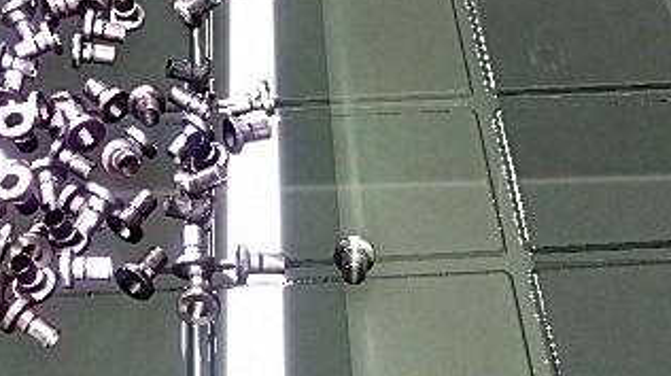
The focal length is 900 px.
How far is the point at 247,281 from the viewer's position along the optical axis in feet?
0.636

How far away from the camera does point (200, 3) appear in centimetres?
23.5

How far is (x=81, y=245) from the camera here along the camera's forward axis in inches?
7.71

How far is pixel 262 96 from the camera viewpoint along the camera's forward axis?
21.7cm

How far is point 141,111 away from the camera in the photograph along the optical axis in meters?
0.213

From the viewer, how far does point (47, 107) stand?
217 millimetres

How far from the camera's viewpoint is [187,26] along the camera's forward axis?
0.238 meters
